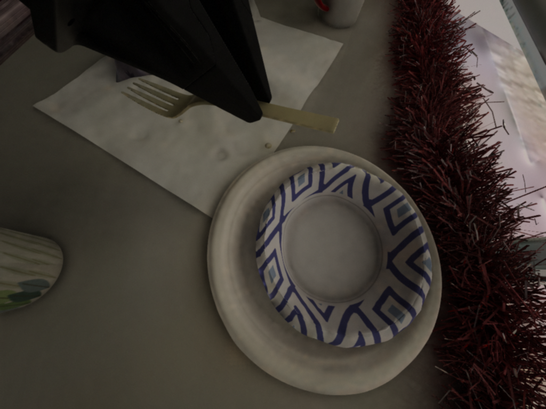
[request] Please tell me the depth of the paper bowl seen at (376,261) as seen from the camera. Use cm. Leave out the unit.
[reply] 17.6
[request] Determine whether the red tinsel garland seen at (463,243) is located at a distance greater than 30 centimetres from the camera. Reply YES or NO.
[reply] NO
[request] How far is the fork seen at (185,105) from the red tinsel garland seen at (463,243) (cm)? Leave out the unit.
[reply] 27.8
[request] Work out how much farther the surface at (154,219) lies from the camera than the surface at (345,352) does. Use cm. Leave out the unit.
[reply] 3.5
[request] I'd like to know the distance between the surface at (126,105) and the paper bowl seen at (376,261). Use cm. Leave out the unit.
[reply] 34.7
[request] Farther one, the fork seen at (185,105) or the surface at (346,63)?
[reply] surface at (346,63)
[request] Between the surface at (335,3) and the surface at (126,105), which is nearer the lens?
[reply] surface at (126,105)
